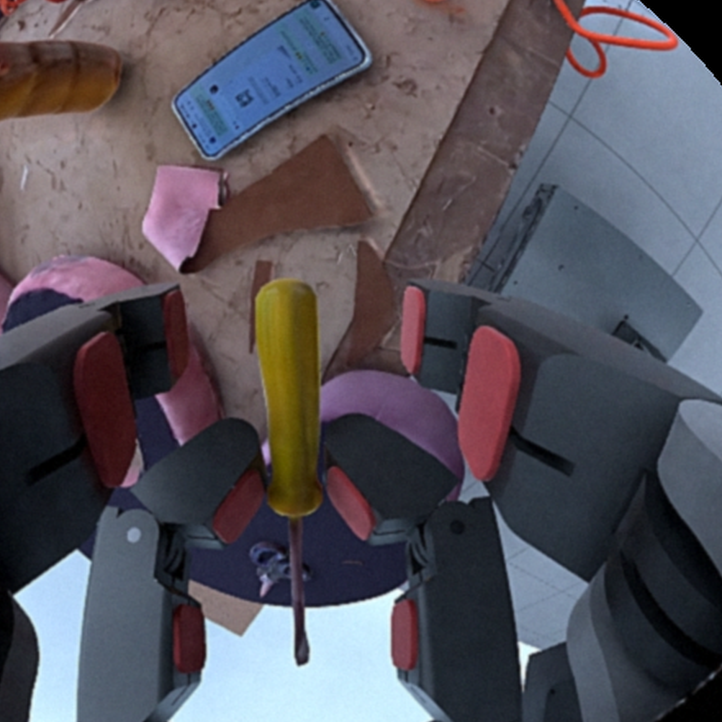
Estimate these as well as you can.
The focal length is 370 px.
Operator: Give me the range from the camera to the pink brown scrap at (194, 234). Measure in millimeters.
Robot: It's 311 millimeters away.
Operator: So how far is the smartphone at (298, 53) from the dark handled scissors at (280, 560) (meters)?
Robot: I'd say 0.530 meters.
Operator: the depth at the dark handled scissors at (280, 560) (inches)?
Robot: Depth: 16.1 inches.
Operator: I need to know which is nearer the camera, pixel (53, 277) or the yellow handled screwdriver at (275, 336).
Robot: It looks like the yellow handled screwdriver at (275, 336) is nearer.
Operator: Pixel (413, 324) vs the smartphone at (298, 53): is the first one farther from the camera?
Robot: No
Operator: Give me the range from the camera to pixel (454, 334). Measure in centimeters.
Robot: 13.4 centimeters.
